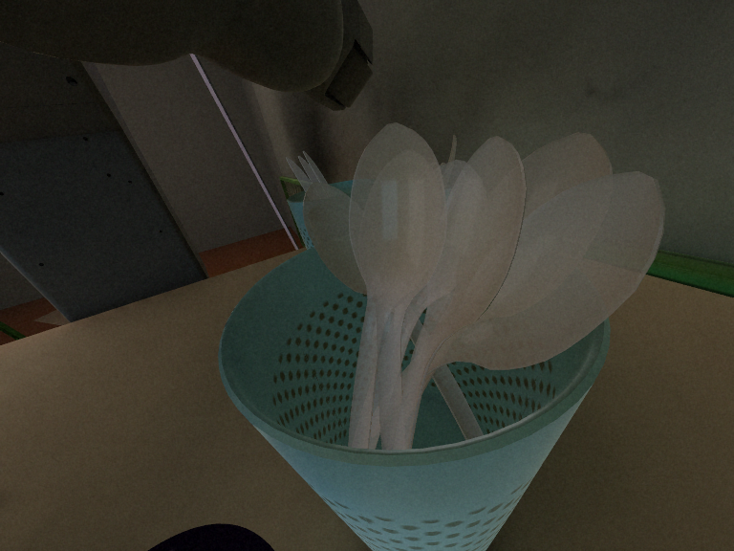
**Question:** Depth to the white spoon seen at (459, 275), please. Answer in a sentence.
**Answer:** Looking through the camera, the white spoon seen at (459, 275) is about 2.9 inches away.

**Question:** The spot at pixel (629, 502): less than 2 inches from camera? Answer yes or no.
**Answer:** no

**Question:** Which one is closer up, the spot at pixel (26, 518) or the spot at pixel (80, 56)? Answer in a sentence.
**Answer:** Comparing the spot at pixel (26, 518) and the spot at pixel (80, 56), the smaller distance from the camera belongs to the spot at pixel (80, 56).

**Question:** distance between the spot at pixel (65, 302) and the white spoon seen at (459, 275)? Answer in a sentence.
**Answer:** The white spoon seen at (459, 275) lies at a distance from the spot at pixel (65, 302) of about 21.3 inches.

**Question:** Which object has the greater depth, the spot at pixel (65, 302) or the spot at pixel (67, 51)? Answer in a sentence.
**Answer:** Given the spot at pixel (65, 302) and the spot at pixel (67, 51), the farther one from the lens is the spot at pixel (65, 302).

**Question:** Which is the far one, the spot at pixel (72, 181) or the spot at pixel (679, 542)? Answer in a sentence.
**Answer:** Out of the spot at pixel (72, 181) and the spot at pixel (679, 542), the one further from the camera is the spot at pixel (72, 181).

